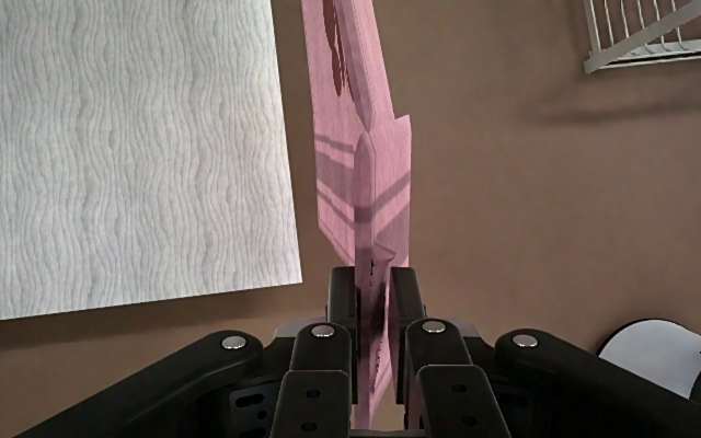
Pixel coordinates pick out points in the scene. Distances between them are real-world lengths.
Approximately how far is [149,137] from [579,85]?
16.54 inches

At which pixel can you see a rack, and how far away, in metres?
(627, 46), 0.560 metres

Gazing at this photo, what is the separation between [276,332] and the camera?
142mm

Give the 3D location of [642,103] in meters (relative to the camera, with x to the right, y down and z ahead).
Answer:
(0.300, -0.119, 0.635)

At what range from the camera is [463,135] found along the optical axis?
58.9 centimetres

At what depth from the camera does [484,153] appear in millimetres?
592

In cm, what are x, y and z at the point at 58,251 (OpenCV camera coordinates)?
(-20.5, 2.3, 43.4)

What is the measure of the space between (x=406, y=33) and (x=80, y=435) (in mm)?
541

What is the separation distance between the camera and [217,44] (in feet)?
1.550

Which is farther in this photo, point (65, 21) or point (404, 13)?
point (404, 13)

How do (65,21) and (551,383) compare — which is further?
(65,21)

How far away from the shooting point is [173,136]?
0.459m

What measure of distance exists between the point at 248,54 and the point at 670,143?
44.3cm

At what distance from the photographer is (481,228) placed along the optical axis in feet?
1.914

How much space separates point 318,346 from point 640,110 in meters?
0.608

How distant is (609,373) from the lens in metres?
0.114

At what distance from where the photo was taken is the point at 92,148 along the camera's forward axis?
445 millimetres

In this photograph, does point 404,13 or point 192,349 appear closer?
point 192,349
